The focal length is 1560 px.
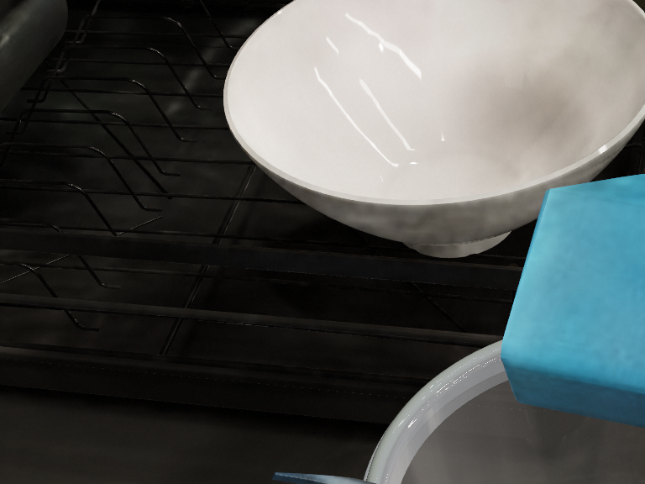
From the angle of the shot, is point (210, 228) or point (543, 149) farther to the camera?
point (210, 228)

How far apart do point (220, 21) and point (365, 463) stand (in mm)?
314

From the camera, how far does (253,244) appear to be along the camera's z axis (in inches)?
29.19

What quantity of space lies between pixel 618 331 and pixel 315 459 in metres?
0.391

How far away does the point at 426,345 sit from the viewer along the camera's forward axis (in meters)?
0.669

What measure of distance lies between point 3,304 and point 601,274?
0.448 m

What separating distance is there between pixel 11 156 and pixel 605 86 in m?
0.326

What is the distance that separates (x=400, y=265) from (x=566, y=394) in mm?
267

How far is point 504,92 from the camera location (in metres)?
0.698

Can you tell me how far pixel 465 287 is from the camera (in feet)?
2.279

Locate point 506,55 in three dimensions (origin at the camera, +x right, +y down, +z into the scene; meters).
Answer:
(0.082, -0.083, 0.700)

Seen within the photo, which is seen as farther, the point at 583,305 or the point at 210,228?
the point at 210,228

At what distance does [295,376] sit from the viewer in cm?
62.0

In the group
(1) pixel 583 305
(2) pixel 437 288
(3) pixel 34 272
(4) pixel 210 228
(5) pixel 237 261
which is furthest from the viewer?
(4) pixel 210 228

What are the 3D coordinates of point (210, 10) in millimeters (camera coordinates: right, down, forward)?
(-62, -128, 864)

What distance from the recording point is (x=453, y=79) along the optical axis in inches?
27.81

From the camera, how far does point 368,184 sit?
2.240ft

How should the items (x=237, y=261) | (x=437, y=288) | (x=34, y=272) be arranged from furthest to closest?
(x=437, y=288) > (x=34, y=272) > (x=237, y=261)

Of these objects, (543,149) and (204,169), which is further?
(204,169)

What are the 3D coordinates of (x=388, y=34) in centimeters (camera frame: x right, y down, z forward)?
(3.0, -9.4, 70.8)

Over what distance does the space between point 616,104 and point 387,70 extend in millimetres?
113

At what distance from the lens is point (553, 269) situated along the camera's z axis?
281 mm

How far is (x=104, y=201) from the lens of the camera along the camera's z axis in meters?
0.783
